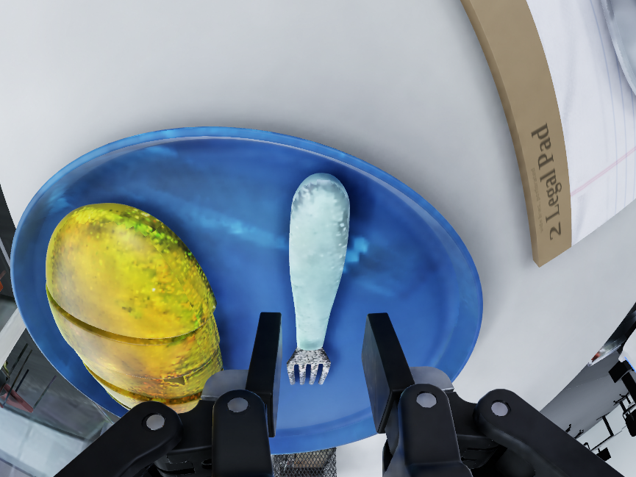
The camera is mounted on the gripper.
The distance between the lens and the yellow toy bread at (104, 286) is 9cm.
The distance from the camera to the surface at (548, 161) comes out to 10cm.
The distance of the yellow toy bread at (104, 286) from the surface at (335, 265) is about 8cm.
The distance from the camera to the surface at (335, 265) is 12cm.
Given the surface at (437, 190) and the surface at (409, 398), the farther one from the lens is the surface at (437, 190).
